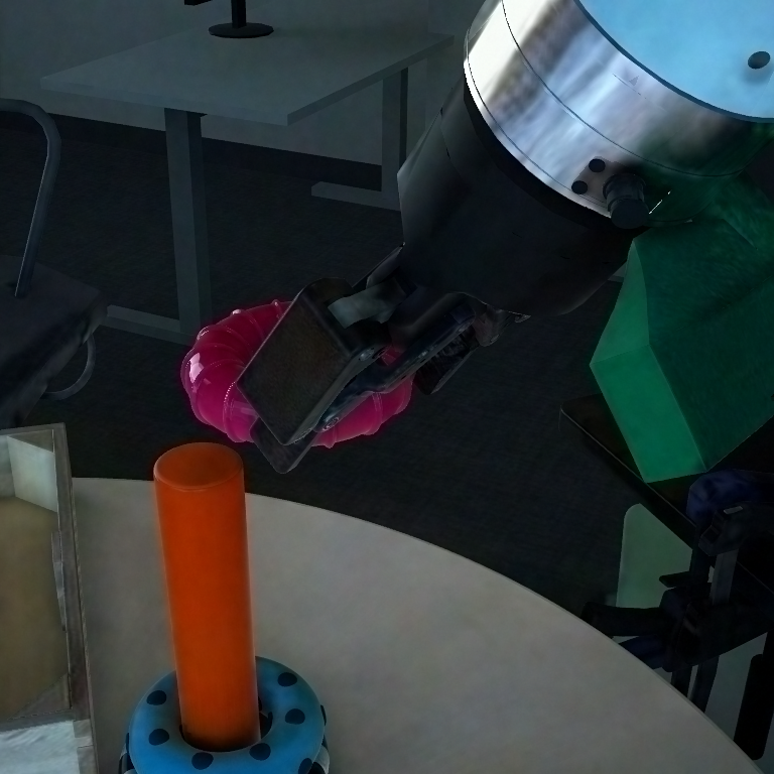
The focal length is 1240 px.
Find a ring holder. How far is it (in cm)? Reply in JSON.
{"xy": [206, 633], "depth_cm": 56.5}
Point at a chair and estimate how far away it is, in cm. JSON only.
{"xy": [56, 300], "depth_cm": 196.8}
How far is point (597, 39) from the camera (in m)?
0.307
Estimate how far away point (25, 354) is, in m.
1.798
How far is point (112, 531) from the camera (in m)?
0.835
